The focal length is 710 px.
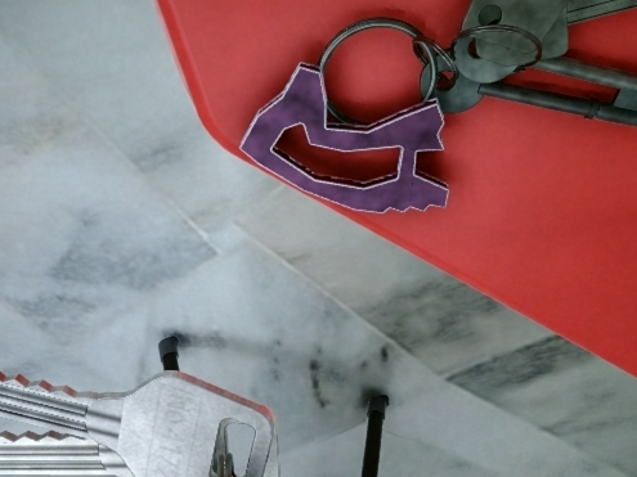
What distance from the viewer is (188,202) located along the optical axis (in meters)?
0.767

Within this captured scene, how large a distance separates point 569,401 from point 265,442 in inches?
35.39

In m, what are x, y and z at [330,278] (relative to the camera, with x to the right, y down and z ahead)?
(0.013, 0.046, 0.820)

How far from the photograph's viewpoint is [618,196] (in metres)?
0.217

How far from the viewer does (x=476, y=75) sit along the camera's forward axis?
19.2cm

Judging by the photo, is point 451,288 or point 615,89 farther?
point 451,288

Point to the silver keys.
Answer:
[182,410]

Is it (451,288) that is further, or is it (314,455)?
(314,455)

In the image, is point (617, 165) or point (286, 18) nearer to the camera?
point (286, 18)

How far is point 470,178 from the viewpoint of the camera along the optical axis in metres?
0.216

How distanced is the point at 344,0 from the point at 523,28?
0.046 meters

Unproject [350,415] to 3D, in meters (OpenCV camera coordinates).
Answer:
(0.044, 0.243, 0.964)

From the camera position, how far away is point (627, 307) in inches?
9.58

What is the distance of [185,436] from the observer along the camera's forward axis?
108 millimetres

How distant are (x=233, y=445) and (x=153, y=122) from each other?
20.54 inches

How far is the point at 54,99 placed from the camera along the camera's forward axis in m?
0.701

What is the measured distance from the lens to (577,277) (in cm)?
23.6

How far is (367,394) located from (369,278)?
20.0 centimetres
